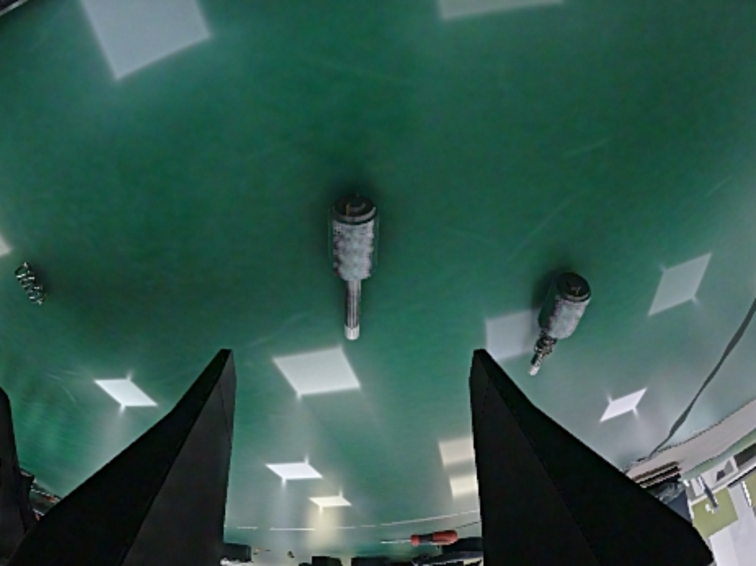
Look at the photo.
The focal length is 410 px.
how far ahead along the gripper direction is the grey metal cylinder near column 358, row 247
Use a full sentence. The remaining forward travel before the fingers are even with the grey metal cylinder near column 358, row 247 is 0.063 meters.
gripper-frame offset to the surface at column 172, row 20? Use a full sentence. Using the gripper's own axes, the move from the fingertips to the surface at column 172, row 20 is 0.065 meters left, 0.112 meters up and 0.050 meters forward.
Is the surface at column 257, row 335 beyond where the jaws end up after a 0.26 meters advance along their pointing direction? no
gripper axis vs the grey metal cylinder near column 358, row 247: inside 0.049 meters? yes
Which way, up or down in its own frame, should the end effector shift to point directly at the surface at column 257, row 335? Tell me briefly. Go down.
